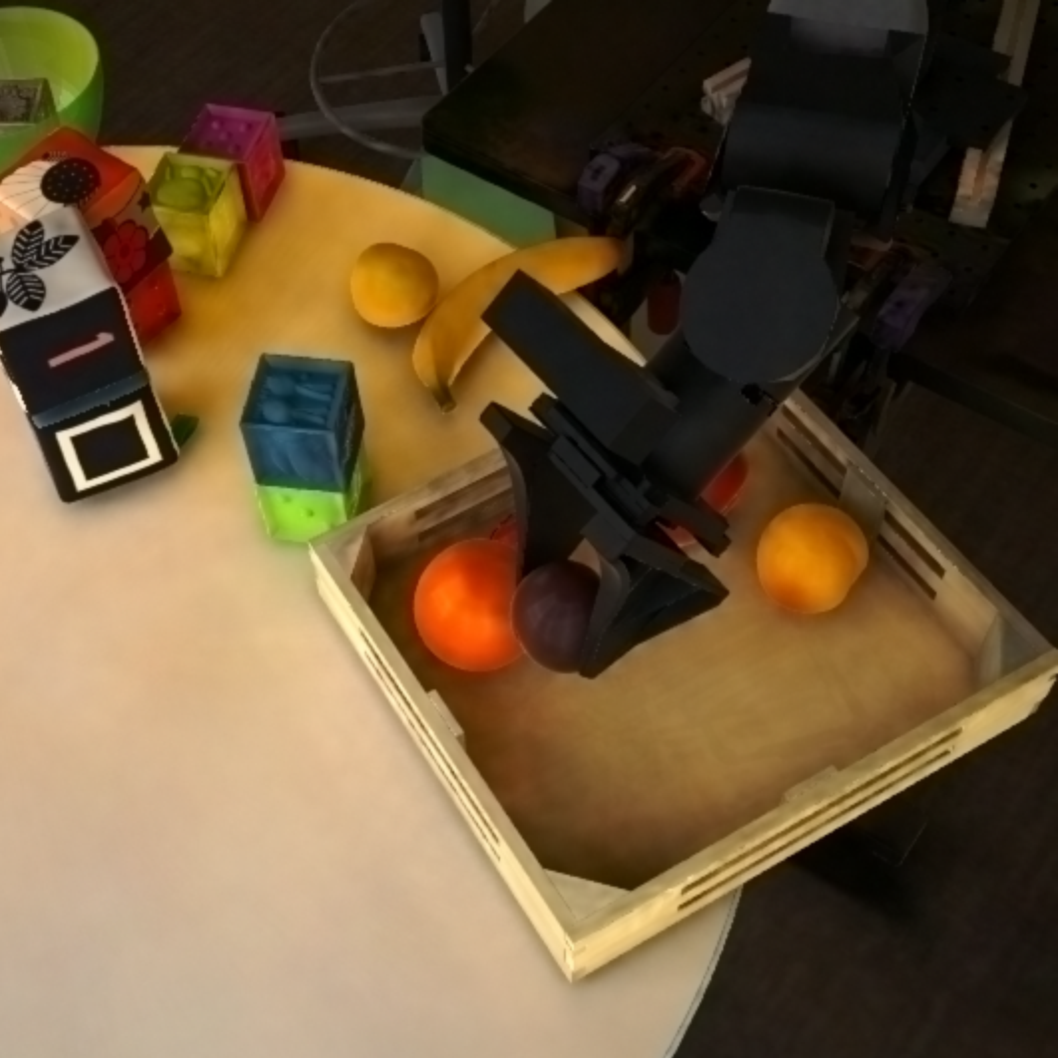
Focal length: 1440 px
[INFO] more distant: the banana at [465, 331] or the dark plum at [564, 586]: banana
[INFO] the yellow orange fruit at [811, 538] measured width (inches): 2
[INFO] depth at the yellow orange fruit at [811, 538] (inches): 31
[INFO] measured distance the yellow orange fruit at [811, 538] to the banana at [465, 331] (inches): 11
